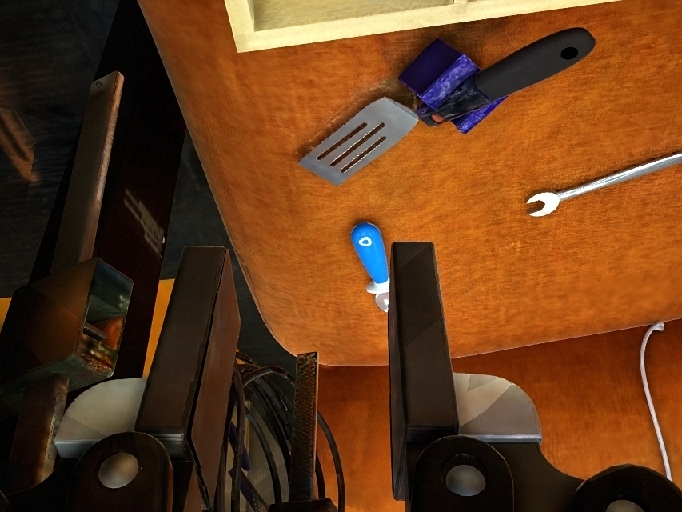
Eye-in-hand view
* **the black handled slotted spatula at (468,91) depth estimate:** 421 mm.
* **depth reading for the coiled cable at (240,400):** 479 mm.
* **less depth (the white cord at (656,325) vs the point at (79,14)):** The white cord at (656,325).
